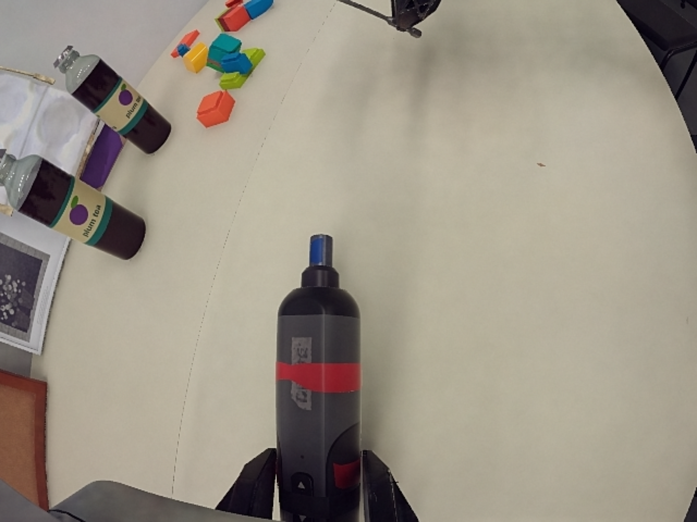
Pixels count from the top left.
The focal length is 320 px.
Along the camera's viewing axis, the yellow block seen at (198, 62) is thirty-six centimetres out.
Between the toy block seen at (249, 60) and the spot at pixel (440, 258), the greater distance from the camera belongs to the toy block seen at (249, 60).
The depth of the spot at pixel (551, 204) is eighteen centimetres.
The camera is separated from the orange block seen at (217, 110) by twenty-eight centimetres.
The real-world distance between the spot at pixel (618, 332) and the yellow block seen at (198, 62) is approximately fifty-five centimetres.
